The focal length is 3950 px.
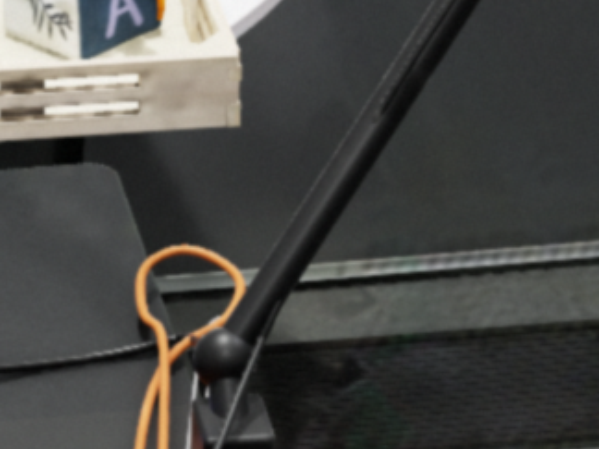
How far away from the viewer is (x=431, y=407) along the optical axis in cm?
383.1

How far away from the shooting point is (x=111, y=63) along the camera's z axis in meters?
2.652

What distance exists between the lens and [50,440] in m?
2.210

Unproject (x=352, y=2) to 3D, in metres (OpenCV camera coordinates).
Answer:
(0.052, -0.218, 3.888)

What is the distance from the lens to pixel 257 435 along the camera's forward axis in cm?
215.9

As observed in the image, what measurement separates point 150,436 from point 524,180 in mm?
1846

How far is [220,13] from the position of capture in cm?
272.4

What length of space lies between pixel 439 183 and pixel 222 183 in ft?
0.737

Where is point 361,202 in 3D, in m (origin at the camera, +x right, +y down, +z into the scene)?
(0.063, -0.022, 3.998)

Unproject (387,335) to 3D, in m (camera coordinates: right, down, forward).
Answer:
(0.088, 0.111, 3.952)

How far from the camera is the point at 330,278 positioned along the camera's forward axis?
4.026m

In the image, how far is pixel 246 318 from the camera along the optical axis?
2184 millimetres

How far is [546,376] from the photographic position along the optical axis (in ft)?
12.755

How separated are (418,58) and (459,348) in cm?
176.0

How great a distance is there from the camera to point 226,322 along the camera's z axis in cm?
219.0
